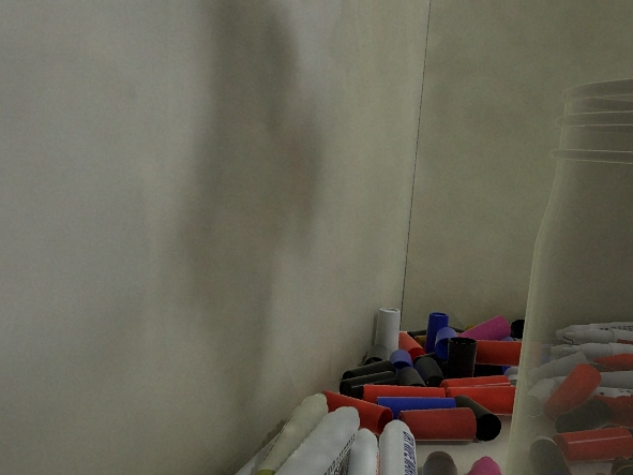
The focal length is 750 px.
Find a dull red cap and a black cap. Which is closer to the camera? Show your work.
Dull red cap: at (422, 422), depth ≈ 40.3 cm
Black cap: at (465, 352), depth ≈ 47.7 cm
Depths: 40.3 < 47.7
Answer: dull red cap
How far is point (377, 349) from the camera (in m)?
0.534
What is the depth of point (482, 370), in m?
0.497
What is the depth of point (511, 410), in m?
0.450
